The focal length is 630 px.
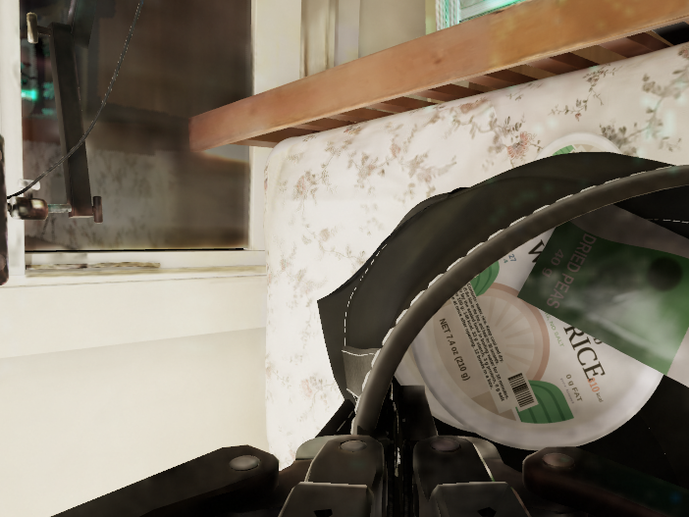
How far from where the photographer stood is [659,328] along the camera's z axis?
30.2cm

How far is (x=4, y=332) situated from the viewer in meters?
1.05

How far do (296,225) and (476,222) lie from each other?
3.017ft

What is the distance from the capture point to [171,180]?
4.304 feet

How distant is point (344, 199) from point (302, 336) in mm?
269

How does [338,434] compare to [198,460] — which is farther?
[338,434]

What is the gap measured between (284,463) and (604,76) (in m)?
0.87

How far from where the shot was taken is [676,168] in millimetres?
124

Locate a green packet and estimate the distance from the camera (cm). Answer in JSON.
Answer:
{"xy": [652, 267], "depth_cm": 30.4}

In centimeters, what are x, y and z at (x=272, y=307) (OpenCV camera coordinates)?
(-13.8, 9.6, 122.2)

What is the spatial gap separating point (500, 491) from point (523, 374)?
0.856 ft

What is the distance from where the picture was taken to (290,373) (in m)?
1.18

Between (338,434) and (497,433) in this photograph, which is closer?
(338,434)

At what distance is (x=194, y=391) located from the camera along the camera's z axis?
1.31m

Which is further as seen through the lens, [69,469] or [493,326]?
[69,469]

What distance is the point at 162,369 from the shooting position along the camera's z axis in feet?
4.14

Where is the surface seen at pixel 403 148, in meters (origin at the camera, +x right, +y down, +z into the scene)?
(0.093, -0.169, 0.975)

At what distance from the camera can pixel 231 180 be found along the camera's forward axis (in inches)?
55.40
